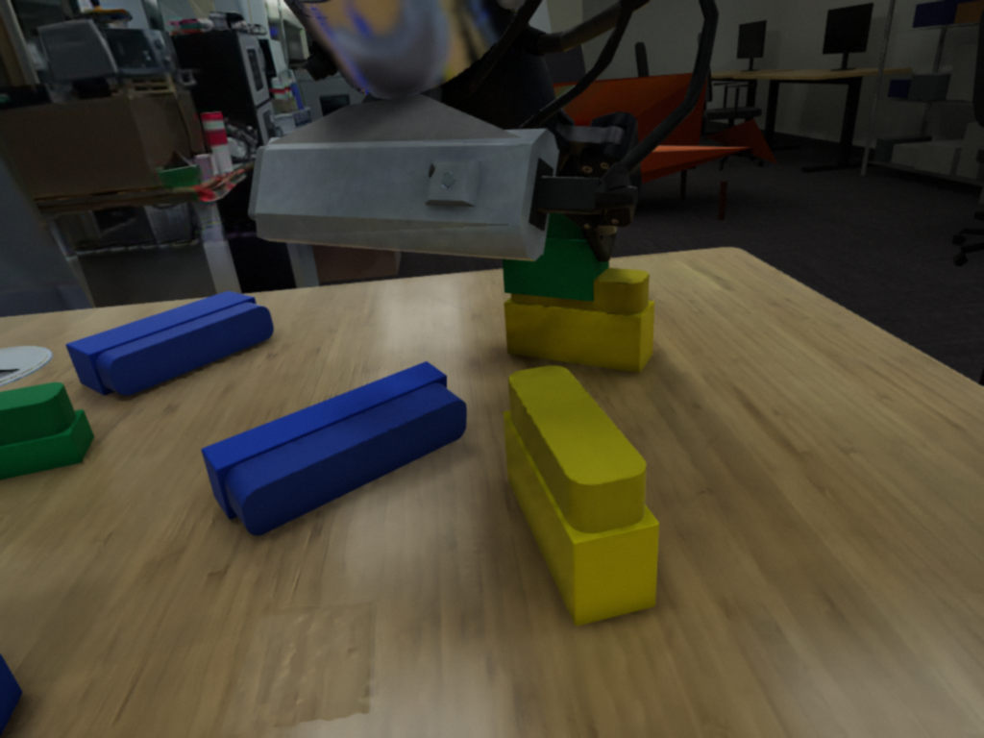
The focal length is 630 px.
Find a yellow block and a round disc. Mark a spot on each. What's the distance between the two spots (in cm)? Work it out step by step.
Yellow block: at (549, 452), depth ≈ 22.7 cm
Round disc: at (13, 359), depth ≈ 50.3 cm
Difference across the image ≈ 40.2 cm
Depth difference = 50.3 - 22.7 = 27.6 cm
Distance = √(difference across the image² + depth difference²) = √(40.2² + 27.6²) = 48.8 cm
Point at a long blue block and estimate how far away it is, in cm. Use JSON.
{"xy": [128, 372], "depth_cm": 42.2}
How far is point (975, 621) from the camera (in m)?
0.216
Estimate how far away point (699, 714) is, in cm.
19.3
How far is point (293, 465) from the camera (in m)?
0.286
